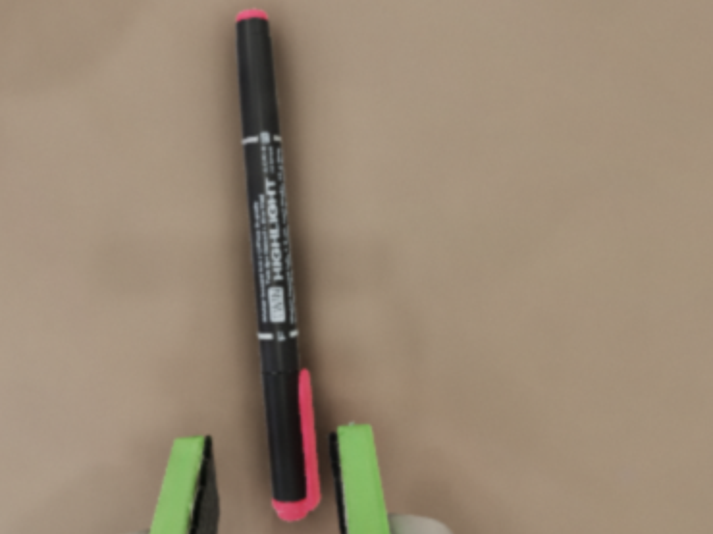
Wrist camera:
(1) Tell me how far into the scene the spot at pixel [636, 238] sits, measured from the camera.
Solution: 18.9 centimeters
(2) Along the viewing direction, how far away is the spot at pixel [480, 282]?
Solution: 18.6 centimeters
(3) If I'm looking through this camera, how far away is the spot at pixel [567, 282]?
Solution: 18.8 centimeters
